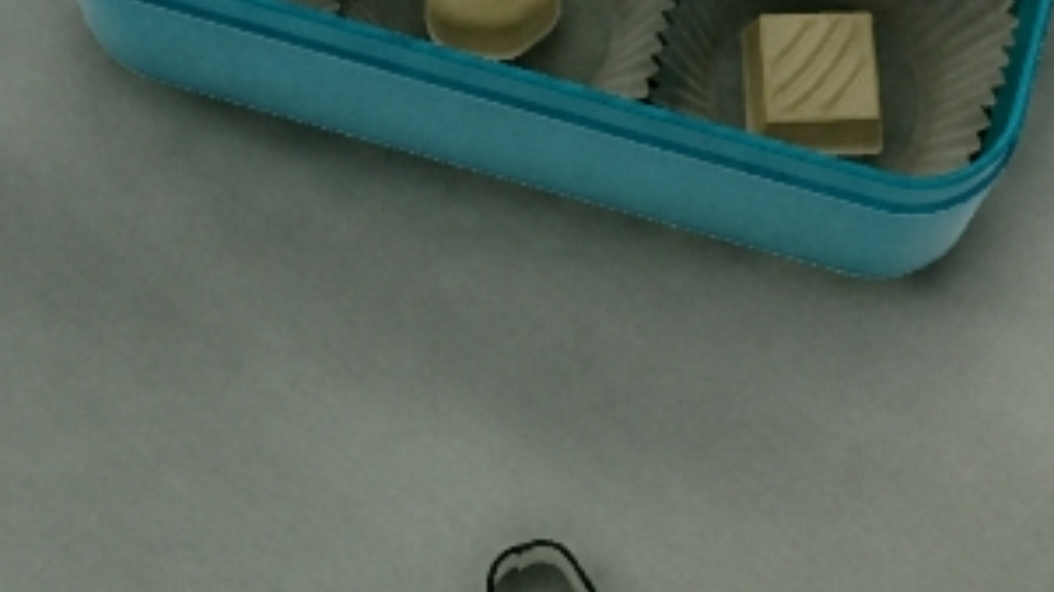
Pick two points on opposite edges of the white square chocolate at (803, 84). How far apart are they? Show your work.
Physical size ≈ 2.8 cm
Edges: (742, 84), (878, 84)
Size in pixels = 878 − 742 = 136 px
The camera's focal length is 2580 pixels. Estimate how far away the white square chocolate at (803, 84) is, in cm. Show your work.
Distance from the camera = focal length × physical size ÷ size in pixels = 2580 × 2.8 ÷ 136 = 53.1 cm
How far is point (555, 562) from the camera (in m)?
0.49
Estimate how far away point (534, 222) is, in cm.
50.8
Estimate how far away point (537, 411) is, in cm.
49.9
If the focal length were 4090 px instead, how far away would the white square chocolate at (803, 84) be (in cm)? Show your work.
Distance from the camera = focal length × physical size ÷ size in pixels = 4090 × 2.8 ÷ 136 = 84.2 cm
